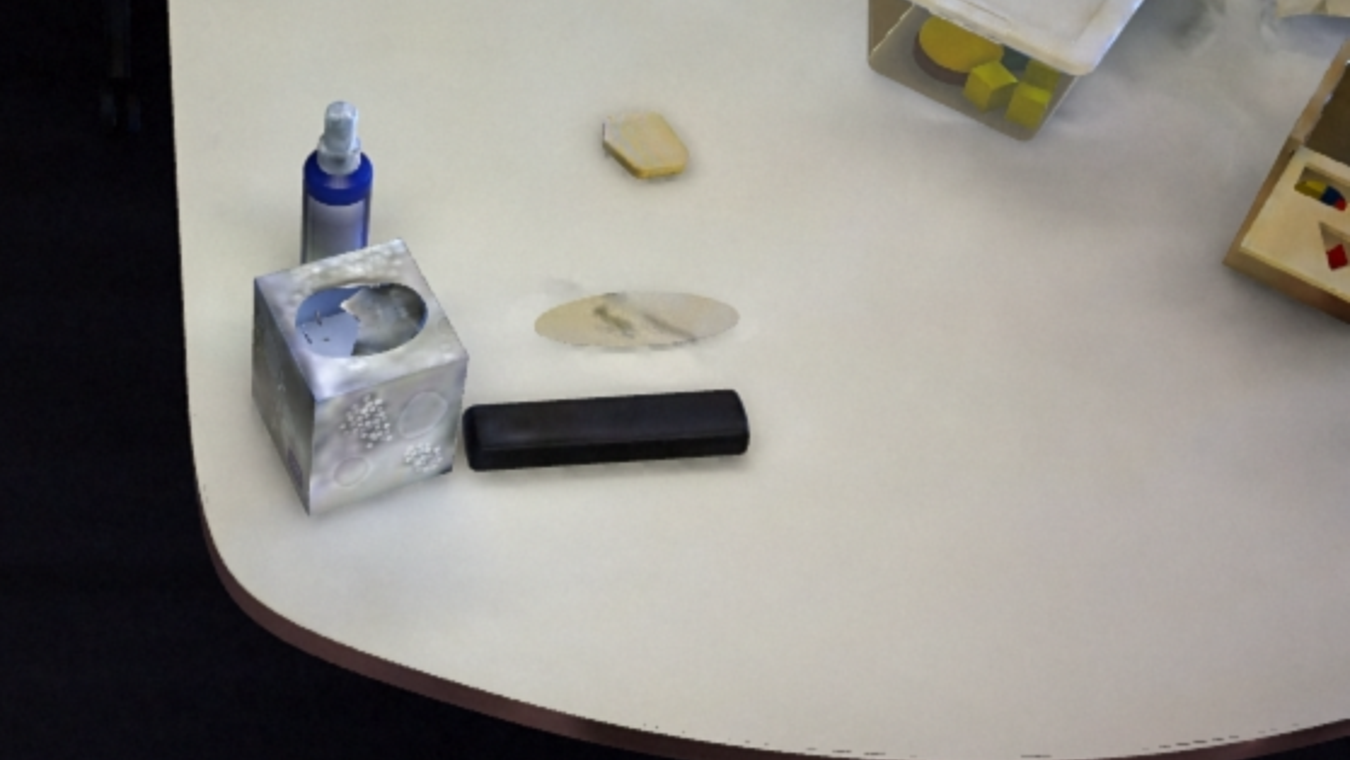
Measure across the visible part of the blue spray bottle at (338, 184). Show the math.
True span ≈ 4.9 cm
Endpoints: (302, 183), (372, 185)
Apparent span = √((372 − 302)² + (185 − 183)²) = 70 px
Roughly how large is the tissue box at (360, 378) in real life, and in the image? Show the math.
True span ≈ 16.9 cm
Endpoints: (322, 259), (395, 488)
Apparent span = √((395 − 322)² + (488 − 259)²) = 240 px
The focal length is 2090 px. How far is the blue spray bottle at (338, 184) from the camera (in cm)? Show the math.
Distance from the camera = focal length × true span ÷ apparent span = 2090 × 4.9 ÷ 70 = 146.3 cm
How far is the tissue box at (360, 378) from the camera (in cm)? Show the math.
Distance from the camera = focal length × true span ÷ apparent span = 2090 × 16.9 ÷ 240 = 147.2 cm
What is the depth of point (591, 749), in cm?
219.0
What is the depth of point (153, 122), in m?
2.759
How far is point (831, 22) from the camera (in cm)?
183.2
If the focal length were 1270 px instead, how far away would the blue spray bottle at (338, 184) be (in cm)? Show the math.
Distance from the camera = focal length × true span ÷ apparent span = 1270 × 4.9 ÷ 70 = 88.9 cm
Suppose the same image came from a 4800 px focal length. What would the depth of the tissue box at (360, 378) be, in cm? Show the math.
Distance from the camera = focal length × true span ÷ apparent span = 4800 × 16.9 ÷ 240 = 338.0 cm
